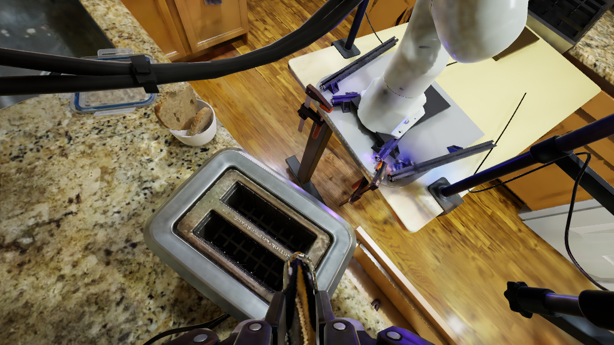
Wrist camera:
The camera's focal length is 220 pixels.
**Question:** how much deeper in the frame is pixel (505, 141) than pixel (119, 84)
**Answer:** approximately 698 mm

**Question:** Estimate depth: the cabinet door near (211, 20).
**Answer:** approximately 1571 mm

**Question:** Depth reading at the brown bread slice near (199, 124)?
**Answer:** approximately 491 mm

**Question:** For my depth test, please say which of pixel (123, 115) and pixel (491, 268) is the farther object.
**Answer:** pixel (491, 268)

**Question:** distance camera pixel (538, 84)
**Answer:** approximately 916 mm

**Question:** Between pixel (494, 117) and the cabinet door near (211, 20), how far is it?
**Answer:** approximately 1786 mm

